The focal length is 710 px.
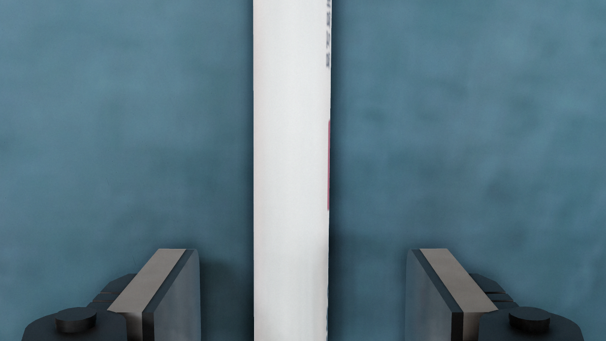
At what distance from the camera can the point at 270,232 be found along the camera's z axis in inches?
5.06

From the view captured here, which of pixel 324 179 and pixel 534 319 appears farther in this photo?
pixel 324 179

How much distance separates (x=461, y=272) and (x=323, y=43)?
4.6cm

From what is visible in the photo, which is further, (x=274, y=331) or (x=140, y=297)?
(x=274, y=331)

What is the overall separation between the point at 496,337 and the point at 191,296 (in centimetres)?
5.9

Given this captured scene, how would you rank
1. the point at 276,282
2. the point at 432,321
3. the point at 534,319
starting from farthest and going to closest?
the point at 276,282 → the point at 432,321 → the point at 534,319

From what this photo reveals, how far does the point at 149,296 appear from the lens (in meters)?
0.102

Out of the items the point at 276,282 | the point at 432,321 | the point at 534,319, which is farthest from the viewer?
the point at 276,282

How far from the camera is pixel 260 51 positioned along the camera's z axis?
0.418 ft

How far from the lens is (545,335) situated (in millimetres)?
85

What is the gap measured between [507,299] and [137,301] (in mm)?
57

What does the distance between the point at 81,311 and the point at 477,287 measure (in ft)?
0.185

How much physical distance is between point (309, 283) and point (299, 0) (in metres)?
0.050

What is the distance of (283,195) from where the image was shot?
0.127m

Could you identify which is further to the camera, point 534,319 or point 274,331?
point 274,331

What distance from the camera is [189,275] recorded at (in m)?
0.123

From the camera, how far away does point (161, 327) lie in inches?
3.96

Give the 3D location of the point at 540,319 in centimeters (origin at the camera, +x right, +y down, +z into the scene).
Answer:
(2.9, 1.8, 8.6)

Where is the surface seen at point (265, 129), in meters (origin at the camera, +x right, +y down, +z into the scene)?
(-0.007, -0.007, 0.128)

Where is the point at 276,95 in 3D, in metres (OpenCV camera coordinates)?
(-0.005, -0.013, 0.126)

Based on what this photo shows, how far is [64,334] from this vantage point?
85 mm

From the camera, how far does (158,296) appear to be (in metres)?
0.102

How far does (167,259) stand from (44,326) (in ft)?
0.114
